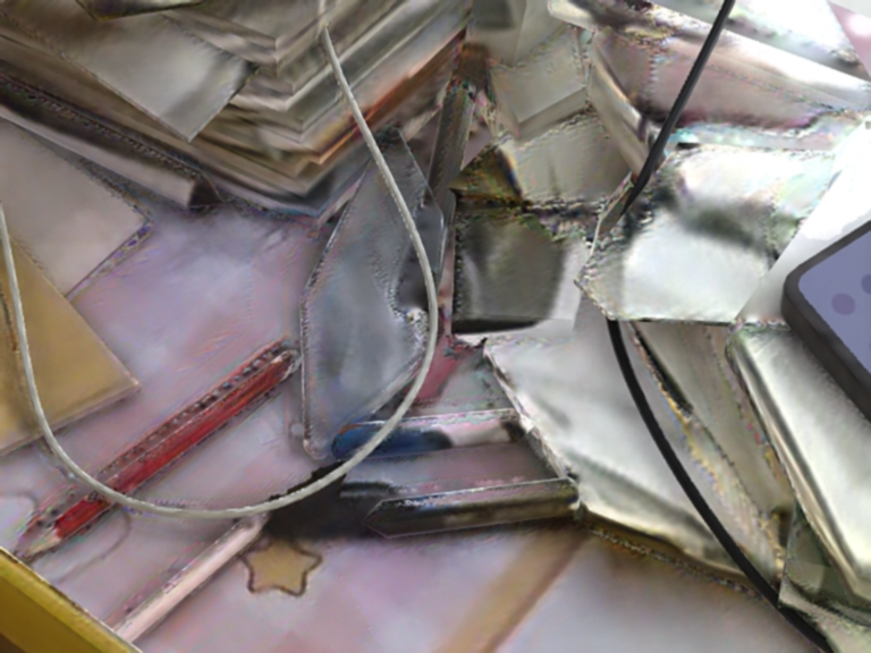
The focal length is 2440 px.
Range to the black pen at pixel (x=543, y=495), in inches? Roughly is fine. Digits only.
30
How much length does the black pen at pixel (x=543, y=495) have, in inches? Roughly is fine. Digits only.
3
